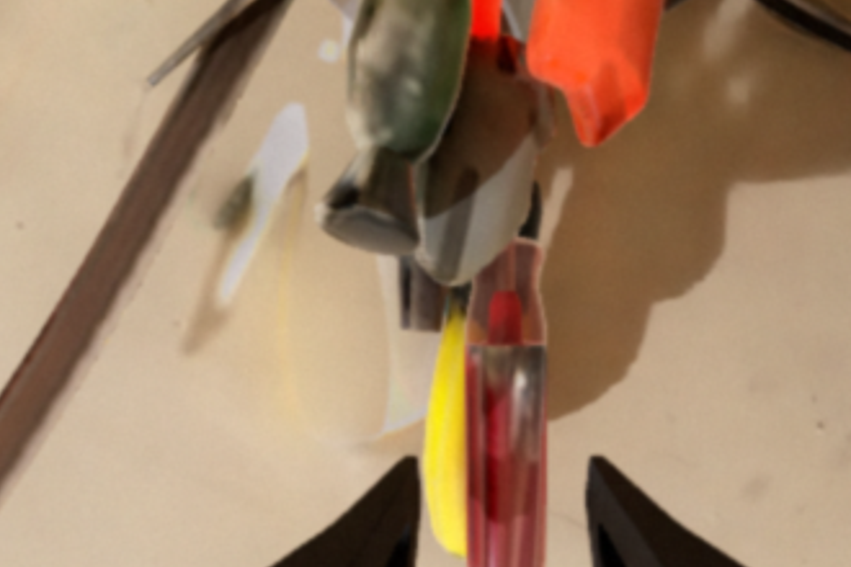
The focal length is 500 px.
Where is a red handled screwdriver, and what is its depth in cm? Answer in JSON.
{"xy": [519, 475], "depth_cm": 11.5}
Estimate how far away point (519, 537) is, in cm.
11.6
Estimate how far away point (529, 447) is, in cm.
11.4
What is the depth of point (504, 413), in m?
0.112
